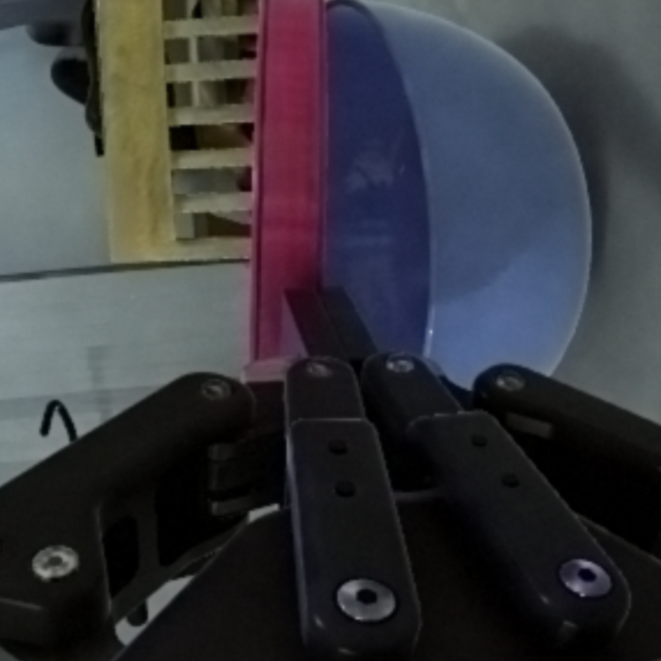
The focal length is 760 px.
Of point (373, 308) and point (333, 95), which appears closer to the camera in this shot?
point (333, 95)

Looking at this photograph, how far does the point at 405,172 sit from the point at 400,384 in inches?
7.73

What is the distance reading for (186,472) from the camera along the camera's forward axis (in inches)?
4.69

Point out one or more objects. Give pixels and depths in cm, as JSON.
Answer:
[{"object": "wooden chair", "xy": [149, 169], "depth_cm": 105.8}]

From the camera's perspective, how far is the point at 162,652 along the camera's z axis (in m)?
0.072

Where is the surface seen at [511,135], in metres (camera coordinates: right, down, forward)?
(0.046, -0.049, 0.184)

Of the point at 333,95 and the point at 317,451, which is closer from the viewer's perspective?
the point at 317,451

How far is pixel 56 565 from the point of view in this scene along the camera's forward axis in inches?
3.06

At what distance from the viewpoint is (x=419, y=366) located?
0.129 metres

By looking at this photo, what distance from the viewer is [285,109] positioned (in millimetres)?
171

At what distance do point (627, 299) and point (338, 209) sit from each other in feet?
0.439

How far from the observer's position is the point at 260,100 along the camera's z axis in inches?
6.66

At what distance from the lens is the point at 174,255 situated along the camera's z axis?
1.078 meters

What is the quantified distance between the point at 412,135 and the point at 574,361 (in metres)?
0.109

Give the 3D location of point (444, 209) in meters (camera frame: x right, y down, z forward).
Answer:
(0.026, -0.028, 0.172)

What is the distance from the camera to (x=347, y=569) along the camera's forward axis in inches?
3.02

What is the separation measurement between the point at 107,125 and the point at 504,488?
1.057m

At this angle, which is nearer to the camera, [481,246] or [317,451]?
[317,451]
